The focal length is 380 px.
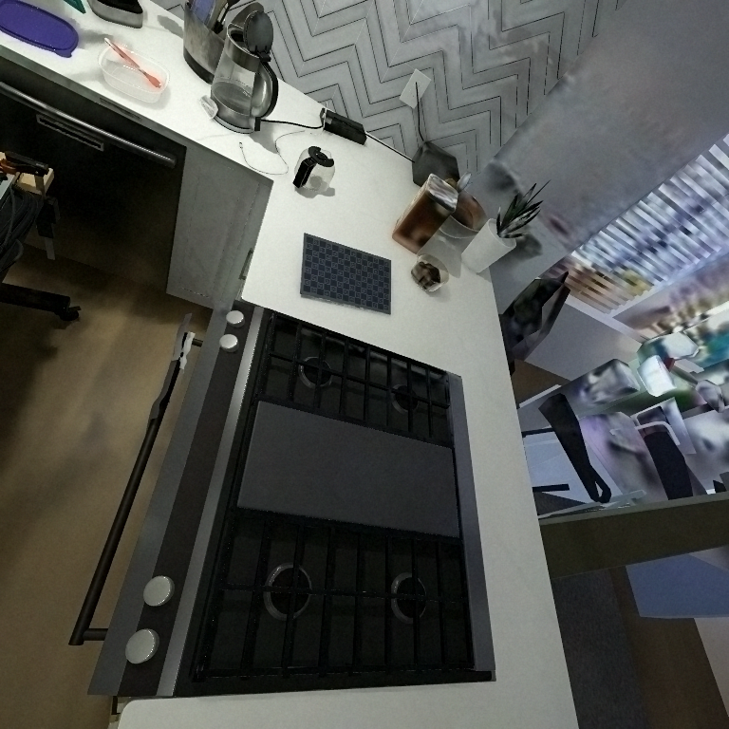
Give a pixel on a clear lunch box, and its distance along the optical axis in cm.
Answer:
(108,56), 107.9 cm

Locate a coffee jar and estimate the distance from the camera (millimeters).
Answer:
[317,173], 1233 millimeters

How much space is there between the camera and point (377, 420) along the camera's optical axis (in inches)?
38.72

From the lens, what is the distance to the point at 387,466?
2.926 feet

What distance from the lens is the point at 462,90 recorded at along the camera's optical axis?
153.2 cm

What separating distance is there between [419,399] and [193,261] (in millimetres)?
1128

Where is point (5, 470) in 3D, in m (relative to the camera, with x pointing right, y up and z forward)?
(-1.214, -0.358, 1.276)

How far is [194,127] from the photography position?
3.791 feet

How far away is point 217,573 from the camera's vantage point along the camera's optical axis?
635 mm

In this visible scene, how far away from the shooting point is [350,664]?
68.1 cm

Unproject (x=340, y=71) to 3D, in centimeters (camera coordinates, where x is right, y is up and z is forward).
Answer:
(-9.6, 116.3, 149.9)

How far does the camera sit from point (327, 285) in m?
1.09

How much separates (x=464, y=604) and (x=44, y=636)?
1270mm

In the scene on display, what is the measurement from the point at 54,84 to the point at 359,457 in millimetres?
1306

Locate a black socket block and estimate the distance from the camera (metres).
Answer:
(346, 127), 1.539 metres

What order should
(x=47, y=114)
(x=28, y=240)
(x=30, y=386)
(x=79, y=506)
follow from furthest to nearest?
(x=28, y=240)
(x=30, y=386)
(x=79, y=506)
(x=47, y=114)

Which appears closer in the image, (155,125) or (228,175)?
(155,125)

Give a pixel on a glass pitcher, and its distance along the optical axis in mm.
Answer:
[243, 102], 1172 mm

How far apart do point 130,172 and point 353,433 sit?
3.762 ft

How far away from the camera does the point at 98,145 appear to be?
1171 mm

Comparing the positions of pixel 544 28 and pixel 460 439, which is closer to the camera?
pixel 460 439

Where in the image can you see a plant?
(501, 241)

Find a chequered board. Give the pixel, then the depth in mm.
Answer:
[346,279], 1128 mm
